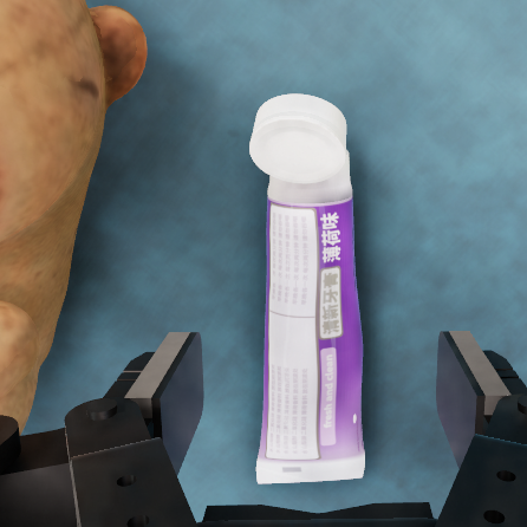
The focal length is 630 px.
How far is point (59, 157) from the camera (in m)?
0.144
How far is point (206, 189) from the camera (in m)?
0.263
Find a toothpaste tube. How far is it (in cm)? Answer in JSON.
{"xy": [325, 416], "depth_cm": 26.2}
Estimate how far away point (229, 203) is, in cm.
26.4
